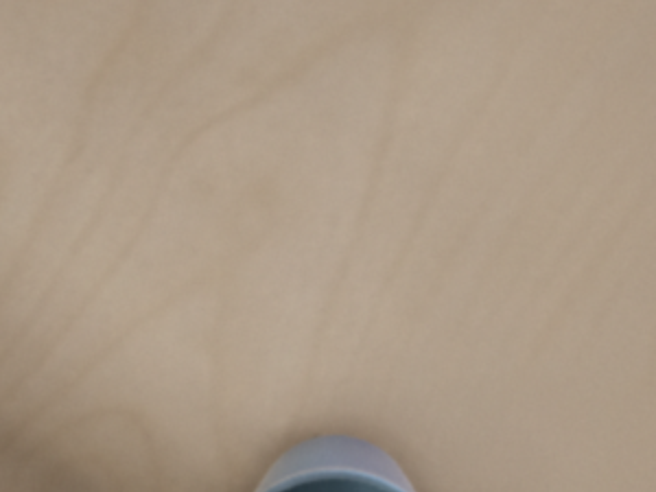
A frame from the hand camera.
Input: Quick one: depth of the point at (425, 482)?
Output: 23.9 cm
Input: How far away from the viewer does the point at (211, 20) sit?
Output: 22.2 cm
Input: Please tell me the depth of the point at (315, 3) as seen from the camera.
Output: 22.1 cm
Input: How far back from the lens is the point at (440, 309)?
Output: 23.2 cm
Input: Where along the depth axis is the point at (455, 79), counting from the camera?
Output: 22.4 cm
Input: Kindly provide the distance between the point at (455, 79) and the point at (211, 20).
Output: 6.8 cm
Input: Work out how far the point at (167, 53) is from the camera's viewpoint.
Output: 22.3 cm
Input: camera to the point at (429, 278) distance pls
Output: 23.1 cm
